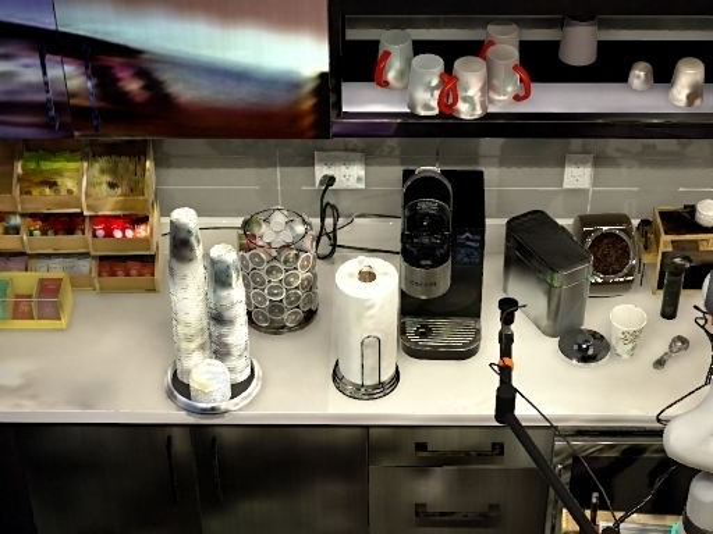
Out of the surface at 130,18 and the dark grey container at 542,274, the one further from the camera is the dark grey container at 542,274.
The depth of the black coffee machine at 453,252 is 3.66 m.
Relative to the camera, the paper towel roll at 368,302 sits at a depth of 3.44 m.
